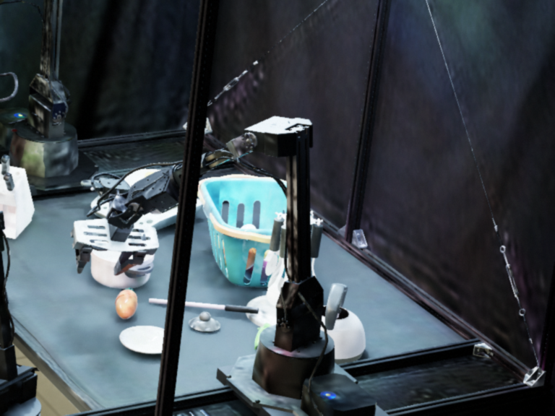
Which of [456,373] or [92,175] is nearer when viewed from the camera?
[456,373]

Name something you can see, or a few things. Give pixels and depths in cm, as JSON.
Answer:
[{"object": "long thin stick", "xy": [243, 308], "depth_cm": 381.2}, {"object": "white round dish", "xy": [138, 339], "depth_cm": 369.0}, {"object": "small toy lid", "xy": [204, 321], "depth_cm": 375.8}, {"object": "orange carrot", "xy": [123, 305], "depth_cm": 374.9}]

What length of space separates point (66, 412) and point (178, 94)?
0.880 m

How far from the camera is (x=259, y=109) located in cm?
439.4

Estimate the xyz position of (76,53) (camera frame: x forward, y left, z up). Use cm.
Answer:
(438.5, 41.0, 31.5)

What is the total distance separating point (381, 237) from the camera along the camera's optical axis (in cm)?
407.6

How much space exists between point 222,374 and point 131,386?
0.151 m

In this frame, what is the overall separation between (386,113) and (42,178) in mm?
694

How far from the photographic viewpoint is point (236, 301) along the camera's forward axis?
3879mm

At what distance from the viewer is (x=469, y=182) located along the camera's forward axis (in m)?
3.818

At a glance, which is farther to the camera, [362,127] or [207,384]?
[362,127]

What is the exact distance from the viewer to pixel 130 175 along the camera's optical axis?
4.203 m

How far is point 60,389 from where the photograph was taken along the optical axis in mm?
3552

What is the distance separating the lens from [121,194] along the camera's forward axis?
12.006ft

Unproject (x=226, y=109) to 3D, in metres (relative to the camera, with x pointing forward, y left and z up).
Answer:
(4.504, 0.106, 0.206)

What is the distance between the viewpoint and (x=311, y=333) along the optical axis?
351.7 cm

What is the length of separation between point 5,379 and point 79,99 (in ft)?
4.283

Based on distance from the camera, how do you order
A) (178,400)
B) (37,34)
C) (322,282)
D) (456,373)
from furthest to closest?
(37,34)
(322,282)
(456,373)
(178,400)
